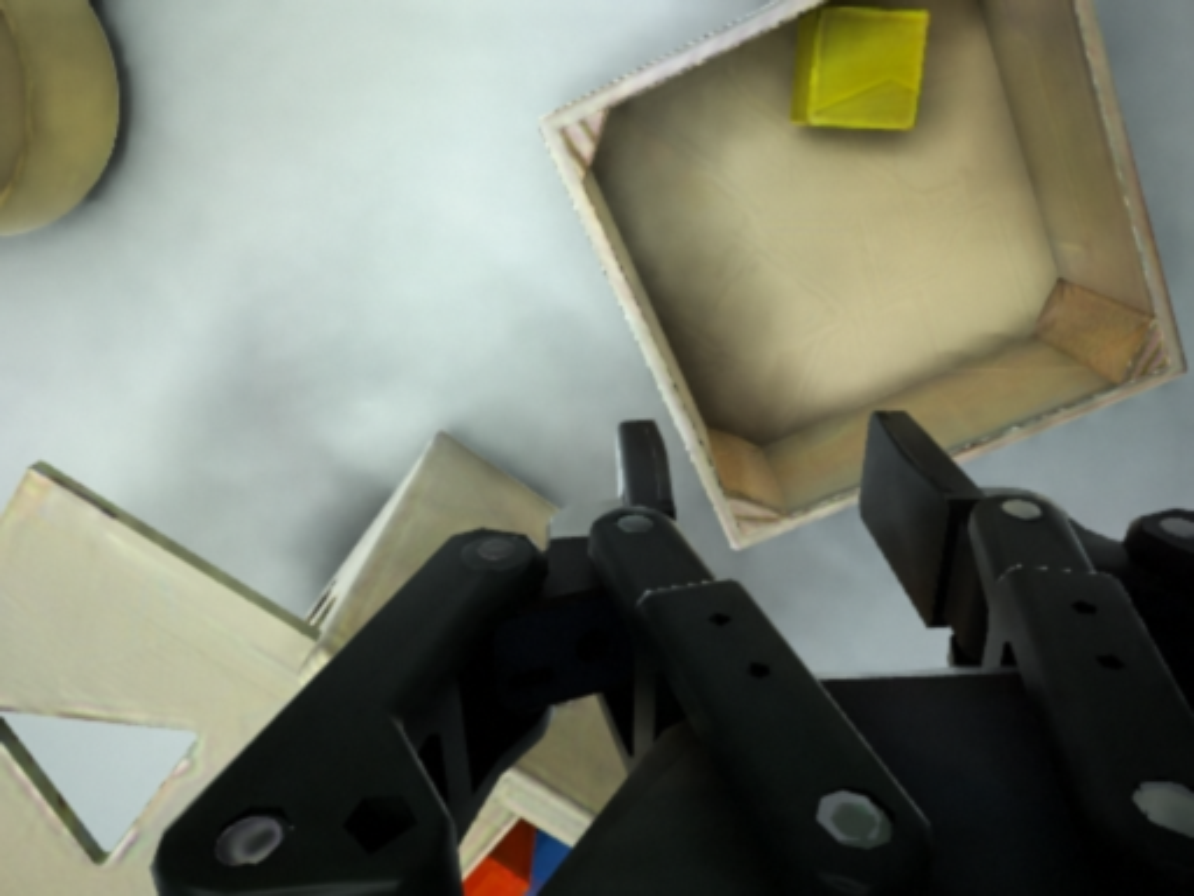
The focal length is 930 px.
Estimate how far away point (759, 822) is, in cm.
7.3
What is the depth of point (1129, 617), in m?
0.094
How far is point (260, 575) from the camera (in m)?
0.345
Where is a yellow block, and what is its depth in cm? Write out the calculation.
Location: (833, 61)
Edge pixels: (795, 64), (923, 70)
Apparent size = √((923 − 795)² + (70 − 64)²) = 128 px
Physical size ≈ 3.6 cm
Distance from the camera = focal length × physical size ÷ apparent size = 930 × 3.6 ÷ 128 = 26.2 cm
